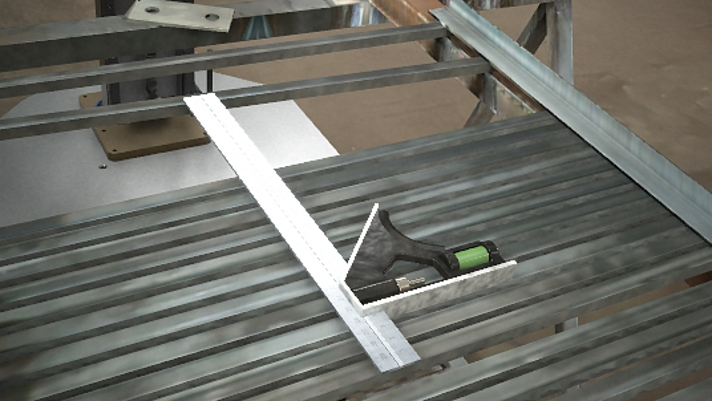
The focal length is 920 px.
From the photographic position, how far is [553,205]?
25.42 inches

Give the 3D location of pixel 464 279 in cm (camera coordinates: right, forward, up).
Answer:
(6.5, 54.5, -4.7)

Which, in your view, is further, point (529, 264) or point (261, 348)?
point (529, 264)

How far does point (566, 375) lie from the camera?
51.1cm

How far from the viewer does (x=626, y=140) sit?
0.704 meters

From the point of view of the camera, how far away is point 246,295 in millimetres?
534

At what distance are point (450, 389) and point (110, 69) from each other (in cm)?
39.5

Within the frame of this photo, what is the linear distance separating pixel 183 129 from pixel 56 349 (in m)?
1.039

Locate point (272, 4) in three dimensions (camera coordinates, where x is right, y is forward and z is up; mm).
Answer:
(-87, 961, 205)

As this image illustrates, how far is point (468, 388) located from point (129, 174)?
100.6 cm

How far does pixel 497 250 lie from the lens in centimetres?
57.2

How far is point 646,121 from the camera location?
2.539 m

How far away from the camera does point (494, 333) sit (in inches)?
20.93

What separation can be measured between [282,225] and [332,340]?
0.308ft

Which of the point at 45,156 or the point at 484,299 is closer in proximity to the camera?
the point at 484,299

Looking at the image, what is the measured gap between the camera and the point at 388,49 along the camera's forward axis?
107.05 inches

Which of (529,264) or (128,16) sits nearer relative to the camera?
(529,264)
